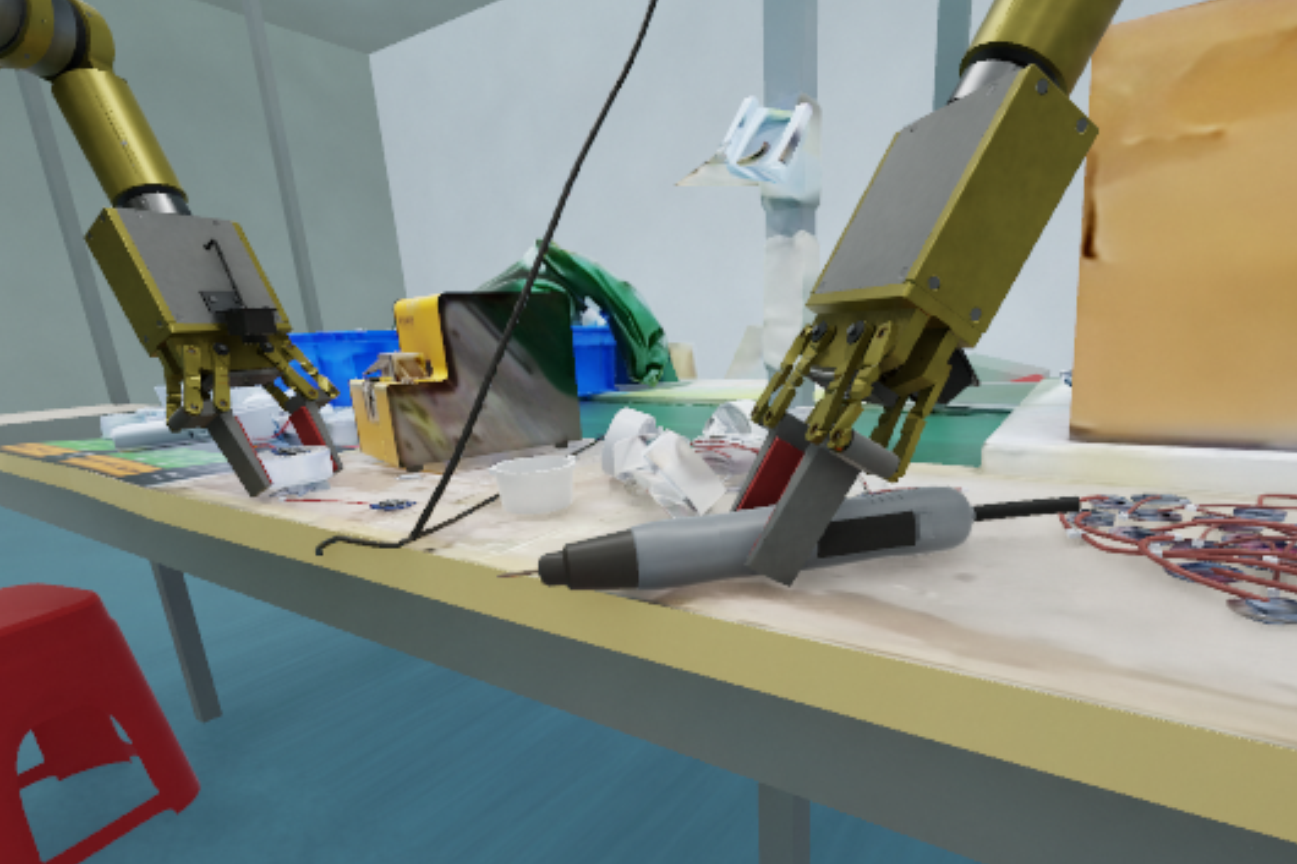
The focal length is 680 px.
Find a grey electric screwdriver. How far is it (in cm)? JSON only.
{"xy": [657, 564], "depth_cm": 28.8}
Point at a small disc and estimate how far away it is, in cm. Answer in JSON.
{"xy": [1205, 569], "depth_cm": 29.5}
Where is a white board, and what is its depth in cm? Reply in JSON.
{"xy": [1041, 454], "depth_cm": 48.3}
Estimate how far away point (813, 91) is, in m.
0.52
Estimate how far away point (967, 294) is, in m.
0.26
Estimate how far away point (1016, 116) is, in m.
0.25
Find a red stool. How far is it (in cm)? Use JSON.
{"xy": [3, 649], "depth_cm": 104.7}
